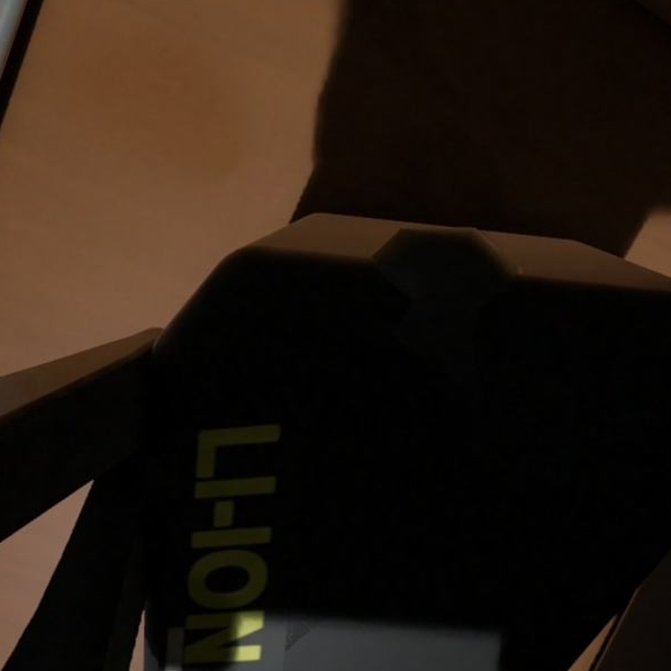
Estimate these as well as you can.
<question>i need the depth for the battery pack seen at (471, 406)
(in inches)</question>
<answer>2.8 inches</answer>
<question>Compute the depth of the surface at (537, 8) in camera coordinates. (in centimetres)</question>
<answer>14.1 centimetres</answer>
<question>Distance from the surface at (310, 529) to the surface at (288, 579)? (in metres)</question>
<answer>0.006 metres</answer>
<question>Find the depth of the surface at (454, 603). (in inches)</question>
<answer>3.0 inches</answer>
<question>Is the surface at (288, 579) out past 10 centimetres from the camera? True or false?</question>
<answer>false</answer>
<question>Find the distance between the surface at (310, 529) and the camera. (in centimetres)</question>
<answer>7.7 centimetres</answer>
